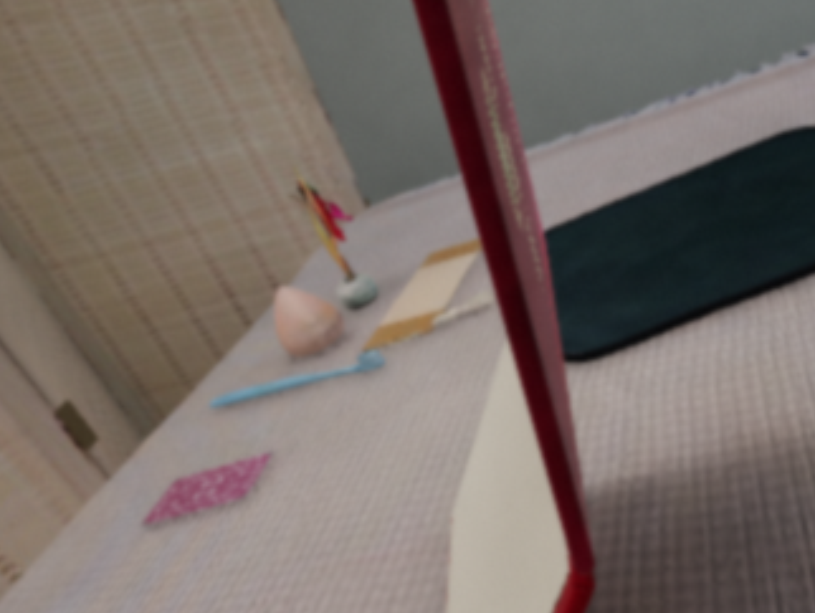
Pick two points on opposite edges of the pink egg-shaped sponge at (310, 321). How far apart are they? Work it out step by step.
True span ≈ 6.1 cm
Opposite edges: (276, 321), (343, 321)
Apparent span = 343 - 276 = 67 px
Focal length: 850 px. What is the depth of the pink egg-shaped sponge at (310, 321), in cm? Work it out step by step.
Distance from the camera = focal length * true span / apparent span = 850 * 6.1 / 67 = 77.4 cm
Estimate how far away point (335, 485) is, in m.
0.566
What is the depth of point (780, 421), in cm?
43.5
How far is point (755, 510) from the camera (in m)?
0.387
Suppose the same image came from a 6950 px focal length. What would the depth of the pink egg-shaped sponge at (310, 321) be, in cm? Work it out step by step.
Distance from the camera = focal length * true span / apparent span = 6950 * 6.1 / 67 = 632.8 cm
